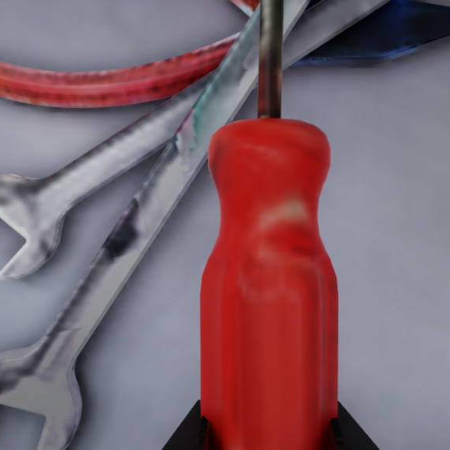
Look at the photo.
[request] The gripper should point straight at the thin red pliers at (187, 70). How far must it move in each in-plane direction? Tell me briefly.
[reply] You'd go 1.9 centimetres left and 4.8 centimetres up.
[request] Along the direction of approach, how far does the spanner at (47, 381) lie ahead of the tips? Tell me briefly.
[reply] Something like 4.3 centimetres.
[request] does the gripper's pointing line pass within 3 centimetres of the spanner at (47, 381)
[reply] Nope
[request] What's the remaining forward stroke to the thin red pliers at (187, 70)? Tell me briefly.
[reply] Something like 7.3 centimetres.
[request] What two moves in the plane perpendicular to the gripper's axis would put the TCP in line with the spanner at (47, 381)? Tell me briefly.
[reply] Shift 5.1 centimetres left and 2.2 centimetres down.
